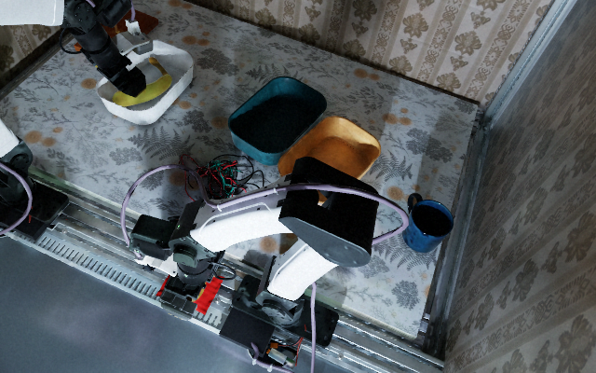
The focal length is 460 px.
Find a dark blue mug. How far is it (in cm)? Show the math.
Pixel: (418, 236)
Endpoints: (414, 250), (435, 200)
Size in pixels = sqrt((435 - 414)**2 + (250 - 200)**2) = 54 px
Actual size ~ 11.7 cm
Depth = focal length * actual size / size in pixels = 460 * 11.7 / 54 = 99.7 cm
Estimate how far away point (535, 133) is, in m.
0.892
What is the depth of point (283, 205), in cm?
52.9
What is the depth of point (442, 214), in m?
0.988
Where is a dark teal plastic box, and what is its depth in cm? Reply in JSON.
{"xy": [271, 125], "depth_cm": 116.0}
